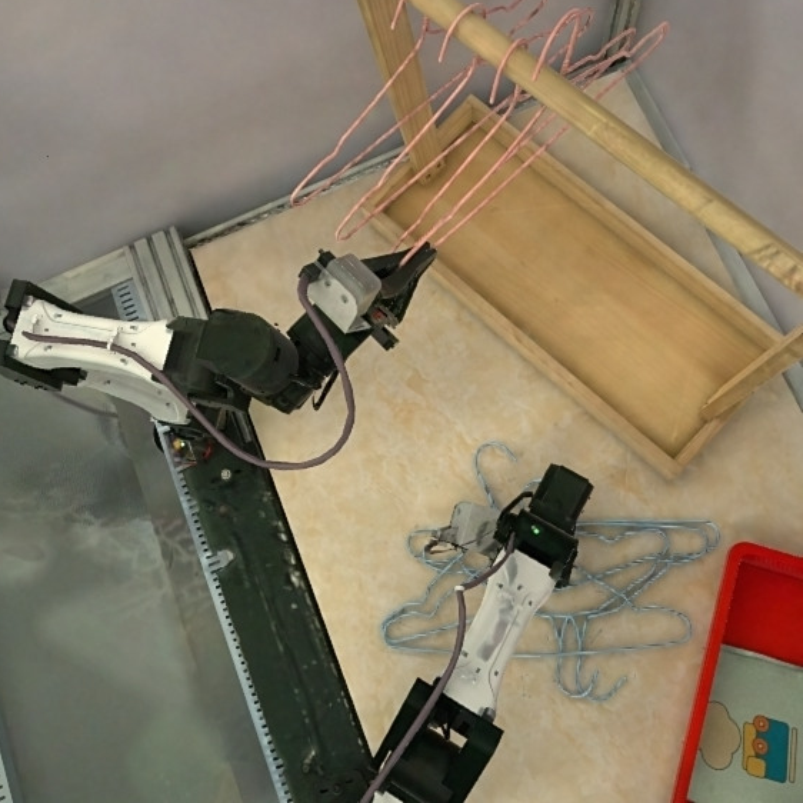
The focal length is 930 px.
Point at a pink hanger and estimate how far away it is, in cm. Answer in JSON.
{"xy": [426, 20], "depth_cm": 90.9}
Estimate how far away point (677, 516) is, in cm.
123.4
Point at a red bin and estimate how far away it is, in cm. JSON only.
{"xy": [745, 622], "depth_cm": 118.7}
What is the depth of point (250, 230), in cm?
142.9
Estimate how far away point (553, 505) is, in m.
1.042
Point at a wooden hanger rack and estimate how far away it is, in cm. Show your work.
Pixel: (563, 255)
Opposite edges: (552, 381), (668, 246)
Apparent size = √((668 - 552)² + (381 - 246)²) = 178 px
True size ≈ 24.5 cm
Distance from the camera = focal length · true size / apparent size = 930 · 24.5 / 178 = 128.0 cm
